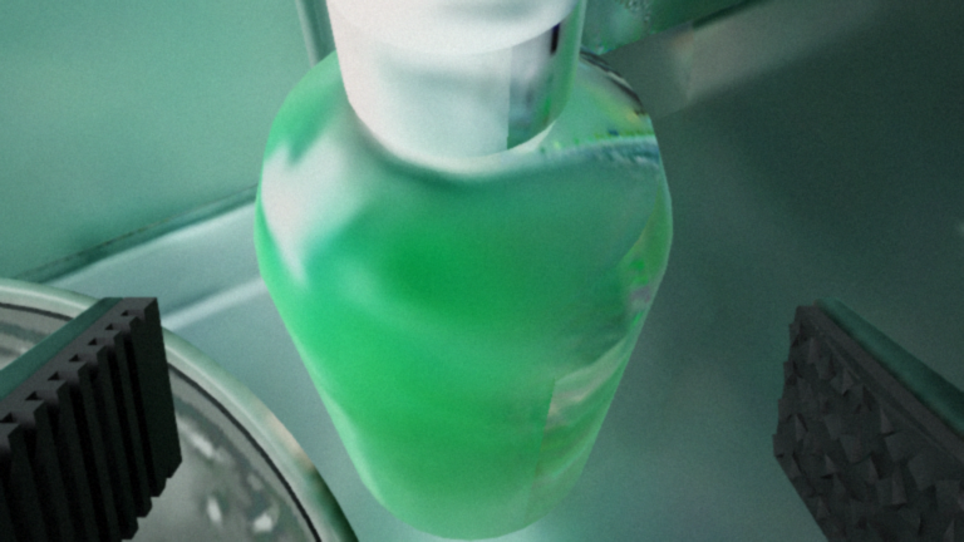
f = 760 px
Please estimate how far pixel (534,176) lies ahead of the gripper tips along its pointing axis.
1.1 cm

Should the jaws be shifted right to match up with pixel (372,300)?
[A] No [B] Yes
A

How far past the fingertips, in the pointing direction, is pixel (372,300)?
0.6 cm

